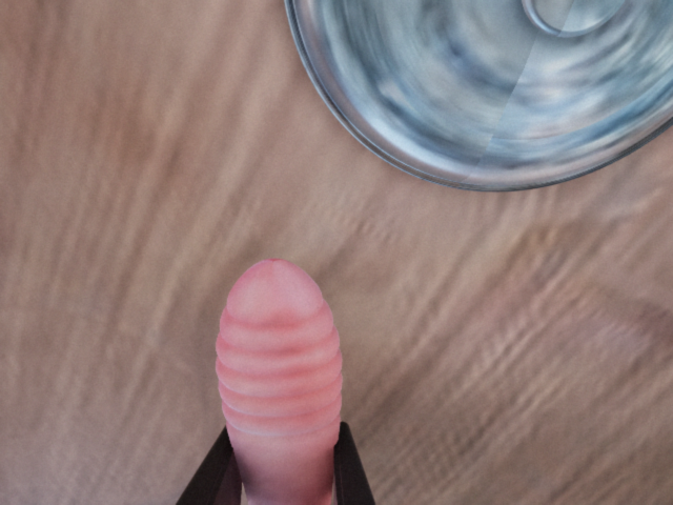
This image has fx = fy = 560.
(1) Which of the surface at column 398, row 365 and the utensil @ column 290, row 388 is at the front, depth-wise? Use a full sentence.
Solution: Of the surface at column 398, row 365 and the utensil @ column 290, row 388, the shallower in depth is the utensil @ column 290, row 388.
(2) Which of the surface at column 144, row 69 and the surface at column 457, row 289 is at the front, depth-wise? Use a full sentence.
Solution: Of the surface at column 144, row 69 and the surface at column 457, row 289, the shallower in depth is the surface at column 144, row 69.
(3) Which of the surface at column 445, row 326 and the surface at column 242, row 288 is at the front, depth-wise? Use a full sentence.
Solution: Of the surface at column 445, row 326 and the surface at column 242, row 288, the shallower in depth is the surface at column 242, row 288.
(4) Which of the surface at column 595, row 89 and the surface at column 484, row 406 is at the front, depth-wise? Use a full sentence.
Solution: Of the surface at column 595, row 89 and the surface at column 484, row 406, the shallower in depth is the surface at column 595, row 89.
